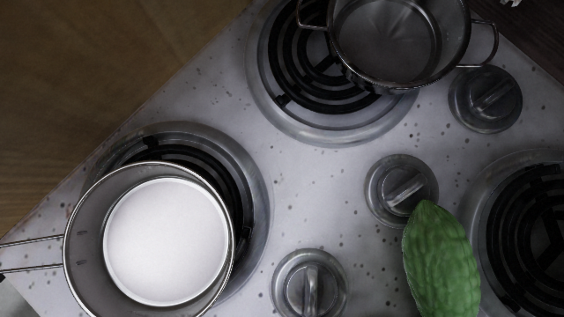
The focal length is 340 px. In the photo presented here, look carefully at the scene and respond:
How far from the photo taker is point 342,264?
0.232m

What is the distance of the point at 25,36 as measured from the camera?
14.0 cm

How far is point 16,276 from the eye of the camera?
0.760 feet

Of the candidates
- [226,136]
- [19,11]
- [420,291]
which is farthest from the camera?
[226,136]

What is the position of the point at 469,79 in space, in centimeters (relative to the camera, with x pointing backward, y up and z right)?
(-24.3, 5.6, 13.2)

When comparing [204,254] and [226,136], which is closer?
[204,254]

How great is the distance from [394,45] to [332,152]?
8.3cm

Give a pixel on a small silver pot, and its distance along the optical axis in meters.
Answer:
(365, 35), 0.233 meters

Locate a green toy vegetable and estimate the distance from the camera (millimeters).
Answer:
(442, 236), 198 millimeters

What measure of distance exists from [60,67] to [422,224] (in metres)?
0.212

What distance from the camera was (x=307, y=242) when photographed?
9.21 inches

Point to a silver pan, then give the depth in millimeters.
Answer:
(129, 238), 215 millimeters

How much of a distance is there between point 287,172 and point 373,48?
10.2 centimetres

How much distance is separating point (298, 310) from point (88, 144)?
0.177 meters

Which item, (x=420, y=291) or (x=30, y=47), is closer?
(x=30, y=47)

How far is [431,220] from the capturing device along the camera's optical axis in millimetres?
203

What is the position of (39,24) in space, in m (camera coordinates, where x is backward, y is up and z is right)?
(-0.141, 0.055, -0.099)

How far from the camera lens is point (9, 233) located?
0.235 meters

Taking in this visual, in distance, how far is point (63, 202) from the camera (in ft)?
0.782

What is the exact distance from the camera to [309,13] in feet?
0.784
